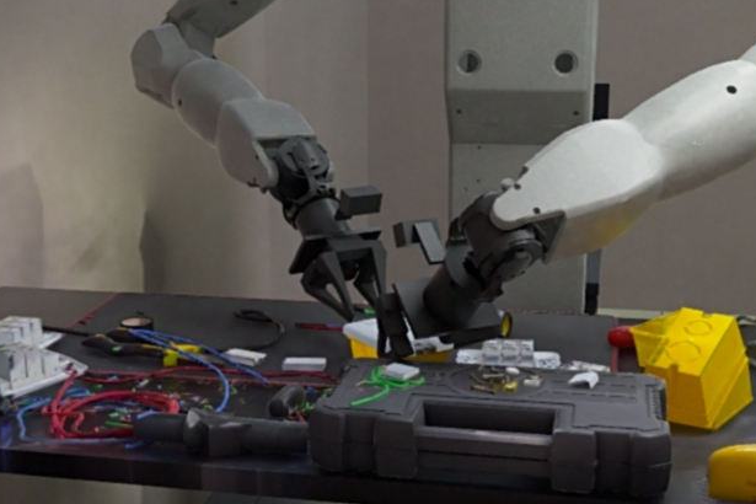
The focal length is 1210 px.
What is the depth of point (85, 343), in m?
1.446
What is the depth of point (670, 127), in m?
1.150
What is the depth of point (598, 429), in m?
1.025
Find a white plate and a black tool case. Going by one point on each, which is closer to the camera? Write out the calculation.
White plate: pixel (25, 370), depth ≈ 131.9 cm
Black tool case: pixel (470, 437), depth ≈ 104.4 cm
Compare the depths: 104.4 < 131.9
Answer: black tool case
